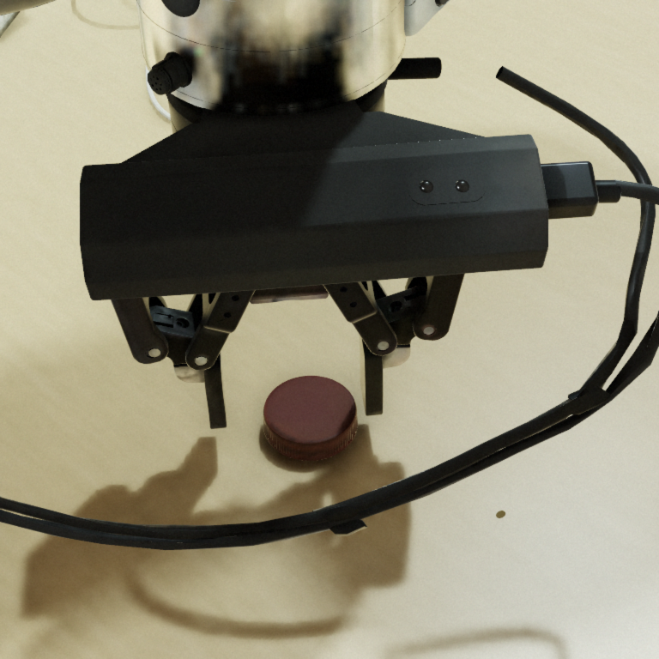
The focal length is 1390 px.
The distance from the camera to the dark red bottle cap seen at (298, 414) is 23.4 inches.
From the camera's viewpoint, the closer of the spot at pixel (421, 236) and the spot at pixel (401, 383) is the spot at pixel (421, 236).
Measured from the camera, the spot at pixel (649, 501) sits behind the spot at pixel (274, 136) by 5.7 inches.
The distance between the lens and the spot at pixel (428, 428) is 23.7 inches.
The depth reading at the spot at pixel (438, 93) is 30.8 inches.
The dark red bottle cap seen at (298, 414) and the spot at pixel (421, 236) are 8.0 inches apart.
